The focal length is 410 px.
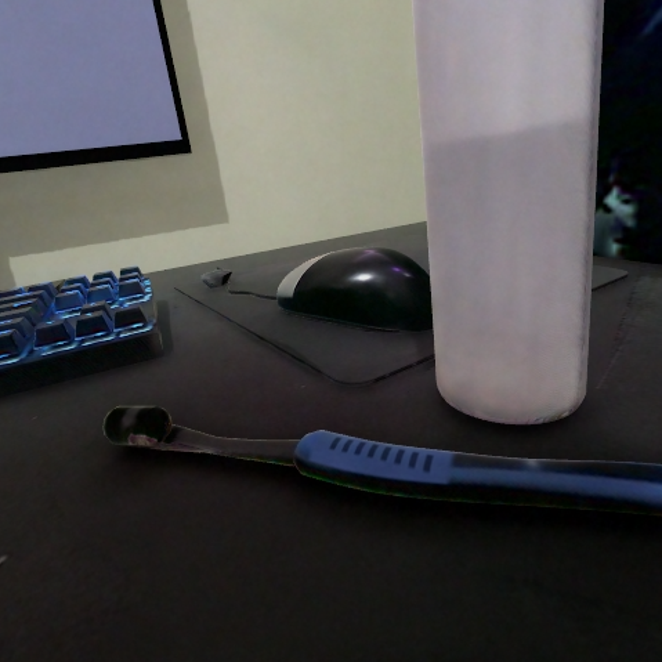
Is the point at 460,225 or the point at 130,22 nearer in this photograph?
the point at 460,225

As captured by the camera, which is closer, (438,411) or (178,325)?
(438,411)

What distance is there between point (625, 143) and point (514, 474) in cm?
27.4

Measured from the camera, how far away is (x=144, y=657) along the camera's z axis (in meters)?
0.08

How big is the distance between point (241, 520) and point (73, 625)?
0.04 metres

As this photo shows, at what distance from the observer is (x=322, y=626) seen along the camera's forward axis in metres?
0.08

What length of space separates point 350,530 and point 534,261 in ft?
0.27

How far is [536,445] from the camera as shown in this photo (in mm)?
124

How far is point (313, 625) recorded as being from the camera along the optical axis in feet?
0.27

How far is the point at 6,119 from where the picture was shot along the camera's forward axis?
1.211 ft

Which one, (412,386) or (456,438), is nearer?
(456,438)

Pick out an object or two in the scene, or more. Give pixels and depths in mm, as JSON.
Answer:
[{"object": "blue toothbrush", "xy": [636, 481], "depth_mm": 94}]

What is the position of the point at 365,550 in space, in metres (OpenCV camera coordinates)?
(0.007, 0.049, 0.097)

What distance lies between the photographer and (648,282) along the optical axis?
0.796 ft

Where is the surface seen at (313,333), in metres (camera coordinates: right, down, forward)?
(-0.011, 0.000, 0.222)

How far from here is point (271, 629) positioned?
0.08m

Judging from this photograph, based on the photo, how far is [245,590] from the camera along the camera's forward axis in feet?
0.30

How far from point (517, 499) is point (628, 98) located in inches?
11.26
